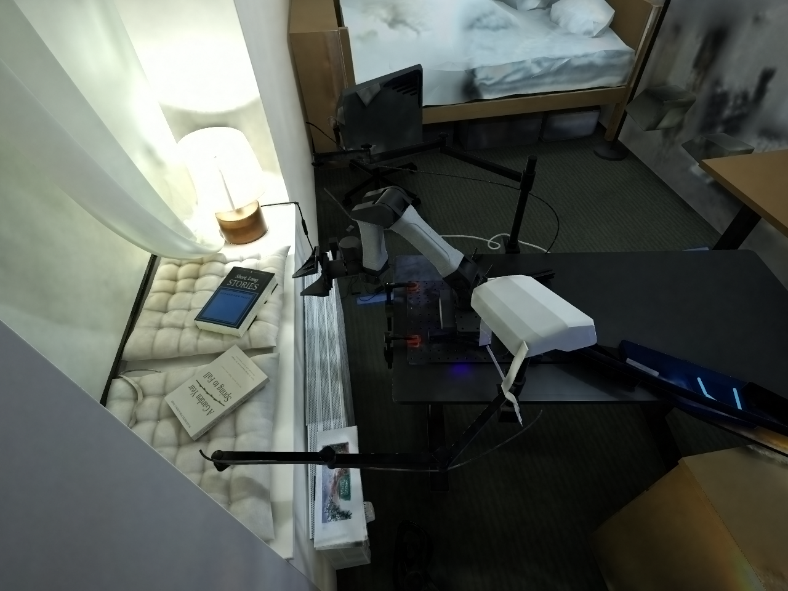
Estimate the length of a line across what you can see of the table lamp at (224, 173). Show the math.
Actual span ≈ 39.4 cm
Opposite edges: (210, 127), (247, 243)
Apparent span = √((247 − 210)² + (243 − 127)²) = 122 px
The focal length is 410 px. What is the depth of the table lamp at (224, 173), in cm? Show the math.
Depth = focal length × actual span / apparent span = 410 × 39.4 / 122 = 132.4 cm
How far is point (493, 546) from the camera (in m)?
1.487
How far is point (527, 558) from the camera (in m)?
1.458
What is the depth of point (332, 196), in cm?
296.8
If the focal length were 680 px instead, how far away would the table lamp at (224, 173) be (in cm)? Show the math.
Depth = focal length × actual span / apparent span = 680 × 39.4 / 122 = 219.6 cm
